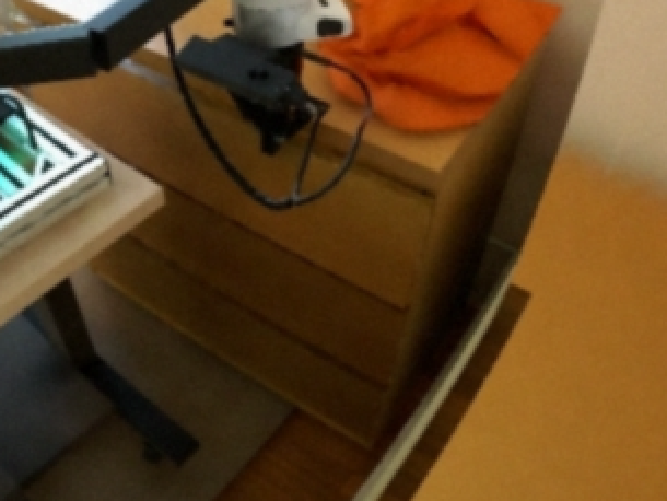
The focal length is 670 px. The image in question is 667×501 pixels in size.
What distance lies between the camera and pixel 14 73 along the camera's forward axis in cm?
30.2

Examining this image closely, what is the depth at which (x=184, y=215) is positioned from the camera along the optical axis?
113.0 centimetres

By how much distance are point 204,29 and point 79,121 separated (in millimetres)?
330

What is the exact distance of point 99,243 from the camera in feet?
2.315

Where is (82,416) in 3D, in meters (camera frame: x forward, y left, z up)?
(1.194, 0.471, -0.331)

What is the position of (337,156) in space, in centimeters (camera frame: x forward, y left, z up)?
(84.3, -0.6, 11.9)

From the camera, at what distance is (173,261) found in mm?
1298

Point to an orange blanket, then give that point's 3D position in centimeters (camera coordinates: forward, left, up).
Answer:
[431, 14], at (84.3, -13.5, 31.1)

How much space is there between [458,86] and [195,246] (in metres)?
0.577

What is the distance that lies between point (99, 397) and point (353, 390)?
48.7cm

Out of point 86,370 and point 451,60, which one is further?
point 86,370

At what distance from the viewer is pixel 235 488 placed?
1.280m

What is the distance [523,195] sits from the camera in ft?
4.488

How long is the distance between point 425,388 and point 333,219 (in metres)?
0.701

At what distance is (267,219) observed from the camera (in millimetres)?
980

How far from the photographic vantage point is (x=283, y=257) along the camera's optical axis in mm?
1040
